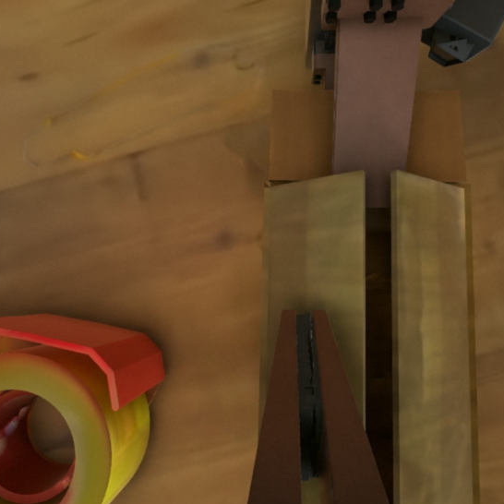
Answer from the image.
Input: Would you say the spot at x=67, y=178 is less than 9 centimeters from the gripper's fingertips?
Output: nope
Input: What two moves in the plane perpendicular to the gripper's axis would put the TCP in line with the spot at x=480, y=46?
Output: right: 7.0 centimeters, then up: 9.1 centimeters
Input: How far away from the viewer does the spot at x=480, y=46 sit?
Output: about 12.4 centimeters
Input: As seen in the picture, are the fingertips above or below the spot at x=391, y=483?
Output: above
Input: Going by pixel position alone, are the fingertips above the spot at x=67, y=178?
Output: nope
